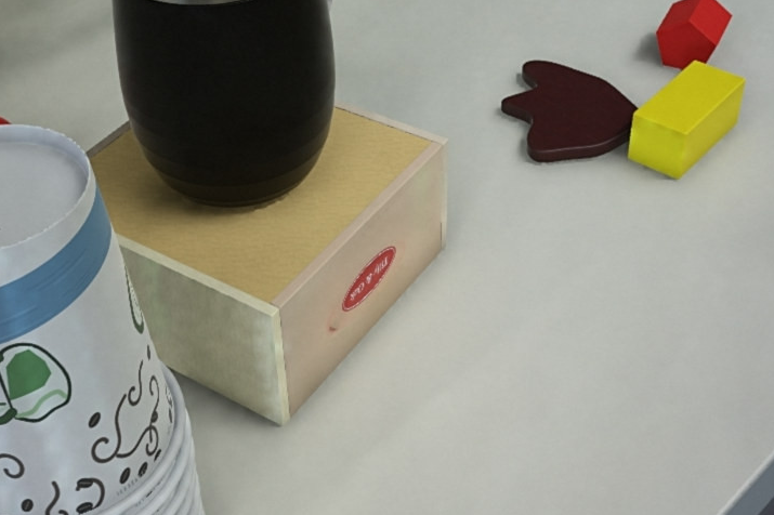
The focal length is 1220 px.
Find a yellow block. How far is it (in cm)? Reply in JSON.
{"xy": [685, 130], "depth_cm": 57.9}
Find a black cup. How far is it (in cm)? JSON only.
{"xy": [180, 36], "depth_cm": 43.8}
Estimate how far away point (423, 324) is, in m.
0.529
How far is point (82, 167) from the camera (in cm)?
35.6
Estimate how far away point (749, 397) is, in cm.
48.7
